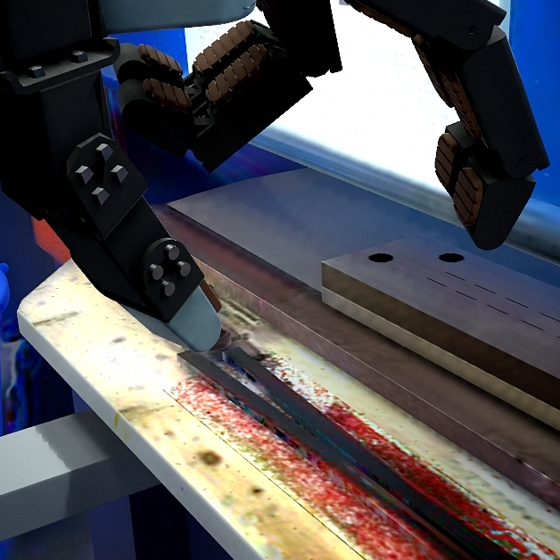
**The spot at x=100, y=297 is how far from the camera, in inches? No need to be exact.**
around 27 inches

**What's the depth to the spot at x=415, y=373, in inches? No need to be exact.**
around 21 inches

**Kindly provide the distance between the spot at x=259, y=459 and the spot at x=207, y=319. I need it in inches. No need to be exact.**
around 8 inches

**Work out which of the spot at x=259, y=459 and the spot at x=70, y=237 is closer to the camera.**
the spot at x=70, y=237

